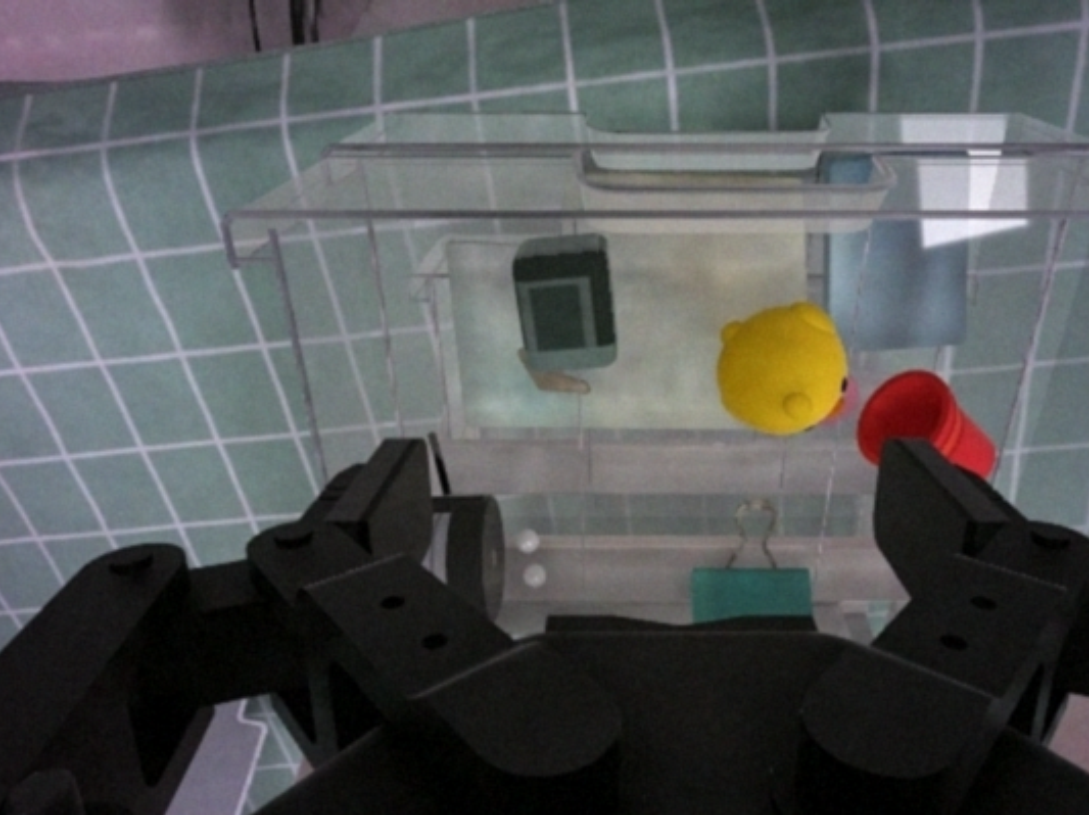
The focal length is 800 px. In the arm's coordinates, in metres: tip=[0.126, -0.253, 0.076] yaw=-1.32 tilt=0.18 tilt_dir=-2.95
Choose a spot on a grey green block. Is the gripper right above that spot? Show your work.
Grey green block: at (587, 321)
Spot straight below the gripper: (643, 328)
Error right in the image ≈ -0.015 m
Error up in the image ≈ 0.010 m
Image right, in the arm's axes = (cos(yaw), sin(yaw)) = (cos(-1.32), sin(-1.32)) = (0.248, -0.969)
Image up, in the arm's axes = (-sin(yaw), cos(yaw)) = (0.969, 0.248)
Move = error right * image right + error up * image up = -0.015 * (0.248, -0.969) + 0.010 * (0.969, 0.248) = (0.006, 0.017) m
New position = tip + move = (0.126, -0.253) + (0.006, 0.017) = (0.132, -0.236) m
Length of the move = sqrt(0.006^2 + 0.017^2) = 0.018 m
Lined up (within 0.02 m)? 0.018 < 0.02, so yes
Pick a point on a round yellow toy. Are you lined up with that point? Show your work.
Round yellow toy: at (806, 360)
Spot straight below the gripper: (643, 328)
Error right in the image ≈ 0.039 m
Error up in the image ≈ 0.002 m
Image right, in the arm's axes = (cos(yaw), sin(yaw)) = (cos(-1.32), sin(-1.32)) = (0.248, -0.969)
Image up, in the arm's axes = (-sin(yaw), cos(yaw)) = (0.969, 0.248)
Move = error right * image right + error up * image up = 0.039 * (0.248, -0.969) + 0.002 * (0.969, 0.248) = (0.012, -0.037) m
New position = tip + move = (0.126, -0.253) + (0.012, -0.037) = (0.138, -0.290) m
Length of the move = sqrt(0.012^2 + (-0.037)^2) = 0.039 m
Lined up (within 0.02 m)? 0.039 >= 0.02, so no
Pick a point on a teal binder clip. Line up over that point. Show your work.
Teal binder clip: at (787, 587)
Spot straight below the gripper: (643, 328)
Error right in the image ≈ 0.047 m
Error up in the image ≈ -0.087 m
Image right, in the arm's axes = (cos(yaw), sin(yaw)) = (cos(-1.32), sin(-1.32)) = (0.248, -0.969)
Image up, in the arm's axes = (-sin(yaw), cos(yaw)) = (0.969, 0.248)
Move = error right * image right + error up * image up = 0.047 * (0.248, -0.969) + (-0.087) * (0.969, 0.248) = (-0.073, -0.067) m
New position = tip + move = (0.126, -0.253) + (-0.073, -0.067) = (0.053, -0.320) m
Length of the move = sqrt((-0.073)^2 + (-0.067)^2) = 0.099 m
Lined up to begin with (within 0.02 m)? 0.099 >= 0.02, so no
